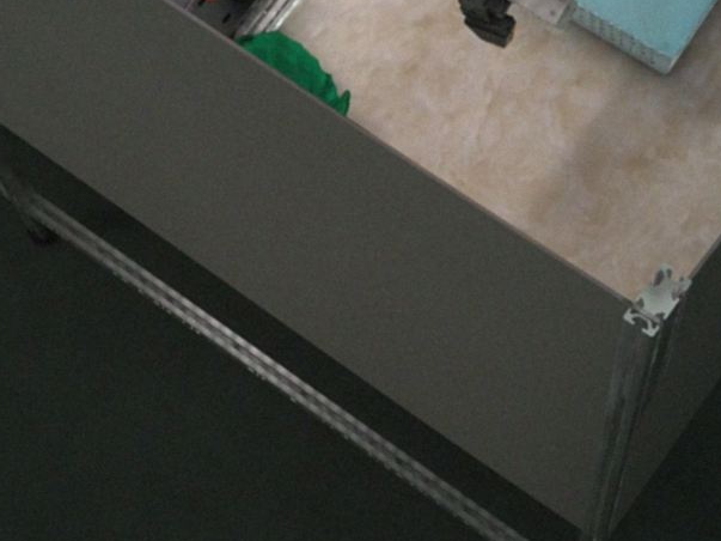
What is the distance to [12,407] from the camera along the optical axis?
3833 millimetres

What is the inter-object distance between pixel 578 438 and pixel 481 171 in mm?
579

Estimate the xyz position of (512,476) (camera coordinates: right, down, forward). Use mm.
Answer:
(187, 254, 3012)

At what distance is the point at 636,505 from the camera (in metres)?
3.737

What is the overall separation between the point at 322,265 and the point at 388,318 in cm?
9.5

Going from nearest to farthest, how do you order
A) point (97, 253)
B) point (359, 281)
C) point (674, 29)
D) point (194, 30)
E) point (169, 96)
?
point (194, 30) → point (169, 96) → point (359, 281) → point (674, 29) → point (97, 253)

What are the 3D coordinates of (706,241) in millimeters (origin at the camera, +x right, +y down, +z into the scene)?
(429, -36, 3038)

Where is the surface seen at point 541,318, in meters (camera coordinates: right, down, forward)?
(0.168, 0.045, 2.277)

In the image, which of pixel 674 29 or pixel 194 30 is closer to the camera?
pixel 194 30

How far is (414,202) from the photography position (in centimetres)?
220.5

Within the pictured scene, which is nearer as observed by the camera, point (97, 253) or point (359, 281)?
point (359, 281)

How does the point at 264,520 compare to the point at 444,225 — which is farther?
the point at 264,520

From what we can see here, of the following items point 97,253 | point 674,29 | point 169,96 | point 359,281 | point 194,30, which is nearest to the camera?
point 194,30

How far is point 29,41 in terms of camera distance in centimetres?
264.6

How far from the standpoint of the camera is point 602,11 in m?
3.128

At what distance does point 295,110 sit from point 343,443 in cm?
165.0

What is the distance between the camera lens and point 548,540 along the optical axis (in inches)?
146.81

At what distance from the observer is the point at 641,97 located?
10.157ft

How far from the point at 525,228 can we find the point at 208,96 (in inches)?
31.29

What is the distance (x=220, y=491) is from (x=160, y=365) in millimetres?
224

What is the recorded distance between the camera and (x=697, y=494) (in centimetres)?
373.7

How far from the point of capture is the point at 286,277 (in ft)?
9.307

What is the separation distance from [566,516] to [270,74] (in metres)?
1.049
